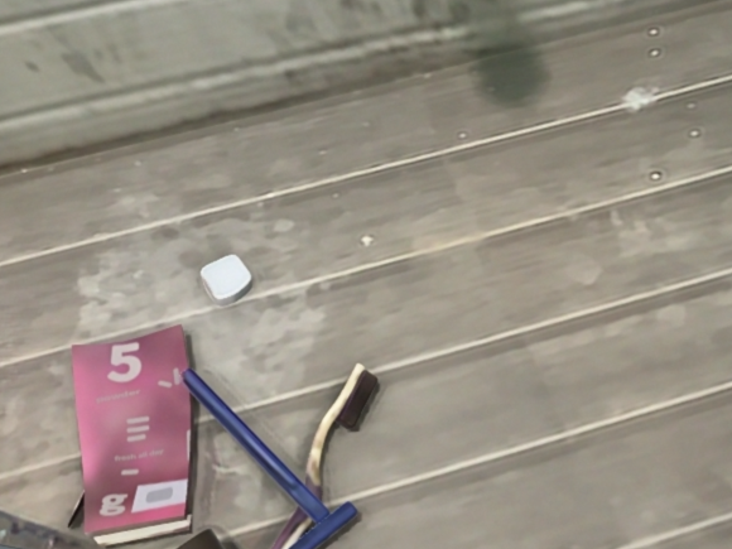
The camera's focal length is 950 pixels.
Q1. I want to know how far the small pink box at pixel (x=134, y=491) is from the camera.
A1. approximately 46.3cm

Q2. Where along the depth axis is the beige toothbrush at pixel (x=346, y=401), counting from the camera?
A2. approximately 48.9cm

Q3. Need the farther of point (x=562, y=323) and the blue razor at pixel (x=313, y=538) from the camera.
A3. point (x=562, y=323)

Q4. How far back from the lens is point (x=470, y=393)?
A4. approximately 50.8cm

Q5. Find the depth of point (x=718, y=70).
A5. approximately 62.6cm

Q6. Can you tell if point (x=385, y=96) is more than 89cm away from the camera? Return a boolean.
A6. false

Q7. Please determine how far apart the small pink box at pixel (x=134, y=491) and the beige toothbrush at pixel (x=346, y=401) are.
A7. approximately 11.6cm

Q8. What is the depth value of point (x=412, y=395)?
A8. approximately 50.6cm

